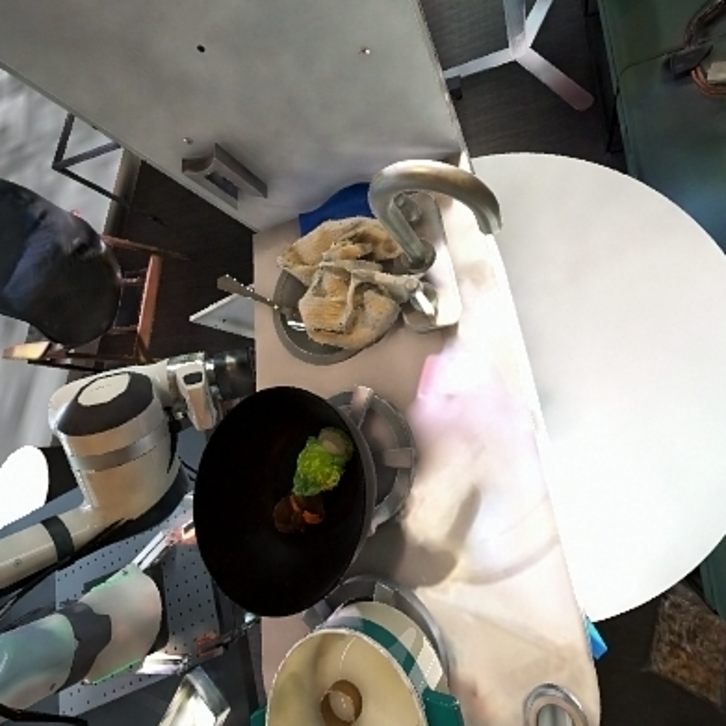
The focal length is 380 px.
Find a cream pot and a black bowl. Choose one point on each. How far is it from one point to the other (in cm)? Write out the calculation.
Cream pot: pixel (372, 634), depth ≈ 26.0 cm
Black bowl: pixel (298, 563), depth ≈ 33.2 cm
Offset in the image plane ≈ 7.2 cm
Depth offset = 33.2 - 26.0 = 7.2 cm
Straight-line distance = √(offset in the image plane² + depth offset²) = √(7.2² + 7.2²) = 10.2 cm
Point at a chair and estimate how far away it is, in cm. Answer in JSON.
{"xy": [56, 253], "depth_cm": 166.4}
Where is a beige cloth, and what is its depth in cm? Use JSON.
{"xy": [342, 314], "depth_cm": 38.8}
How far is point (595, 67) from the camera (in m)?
1.682
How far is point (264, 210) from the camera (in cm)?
47.5
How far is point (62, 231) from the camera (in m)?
1.698
